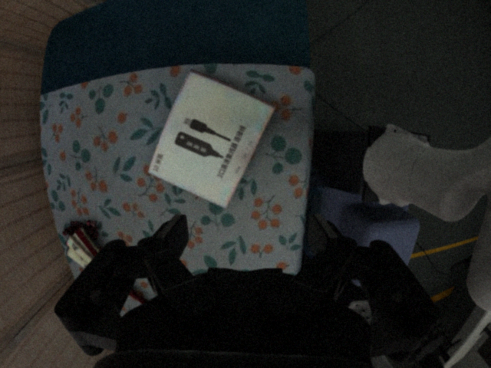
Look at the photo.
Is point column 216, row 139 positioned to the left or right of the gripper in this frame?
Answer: left
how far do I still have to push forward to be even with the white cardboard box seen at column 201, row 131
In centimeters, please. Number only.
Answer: 22.6
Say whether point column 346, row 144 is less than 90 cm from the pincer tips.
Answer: yes
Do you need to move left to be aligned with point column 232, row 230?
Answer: yes
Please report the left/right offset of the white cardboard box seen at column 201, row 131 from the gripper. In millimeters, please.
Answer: 85 left
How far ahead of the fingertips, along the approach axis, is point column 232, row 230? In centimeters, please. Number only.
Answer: 27.3
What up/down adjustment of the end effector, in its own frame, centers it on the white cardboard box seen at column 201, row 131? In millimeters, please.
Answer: 64 up
